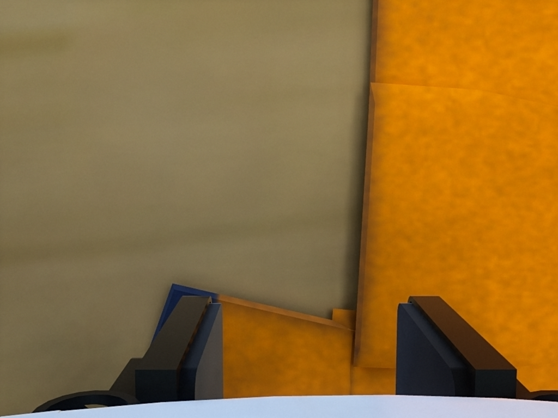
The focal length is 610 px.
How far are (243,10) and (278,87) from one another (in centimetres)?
2.4

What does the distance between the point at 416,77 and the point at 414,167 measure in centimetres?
2.5

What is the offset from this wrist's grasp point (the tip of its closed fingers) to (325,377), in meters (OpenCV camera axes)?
(0.007, 0.016, 0.057)

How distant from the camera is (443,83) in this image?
17.1cm

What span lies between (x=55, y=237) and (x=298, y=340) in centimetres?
7.5

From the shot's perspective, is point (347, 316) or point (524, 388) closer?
point (524, 388)

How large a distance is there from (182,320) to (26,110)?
0.107m

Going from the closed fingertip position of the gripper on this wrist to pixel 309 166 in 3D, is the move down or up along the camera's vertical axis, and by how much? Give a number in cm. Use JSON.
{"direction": "up", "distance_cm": 4.3}

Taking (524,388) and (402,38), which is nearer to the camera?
(524,388)

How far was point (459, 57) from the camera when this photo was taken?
0.171 metres

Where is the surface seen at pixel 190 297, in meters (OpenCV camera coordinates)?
(-0.016, 0.016, 0.109)

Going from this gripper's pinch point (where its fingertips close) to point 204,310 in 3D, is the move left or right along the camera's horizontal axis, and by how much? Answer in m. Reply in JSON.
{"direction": "left", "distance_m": 0.018}

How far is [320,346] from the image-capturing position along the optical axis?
0.173 meters

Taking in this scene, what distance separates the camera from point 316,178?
176mm

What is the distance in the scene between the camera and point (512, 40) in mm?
171

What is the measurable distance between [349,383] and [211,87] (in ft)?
0.304

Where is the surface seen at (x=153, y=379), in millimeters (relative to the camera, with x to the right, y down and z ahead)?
(-15, 21, 74)

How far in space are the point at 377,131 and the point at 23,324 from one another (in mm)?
114

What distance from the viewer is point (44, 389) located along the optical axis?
176 millimetres

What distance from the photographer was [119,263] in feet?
0.577

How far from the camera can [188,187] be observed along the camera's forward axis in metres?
0.175

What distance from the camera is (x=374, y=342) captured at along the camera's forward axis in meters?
0.169

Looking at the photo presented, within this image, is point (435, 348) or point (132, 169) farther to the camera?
point (132, 169)

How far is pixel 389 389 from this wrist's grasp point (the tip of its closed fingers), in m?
0.066

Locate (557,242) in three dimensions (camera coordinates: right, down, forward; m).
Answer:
(0.078, 0.009, 0.172)
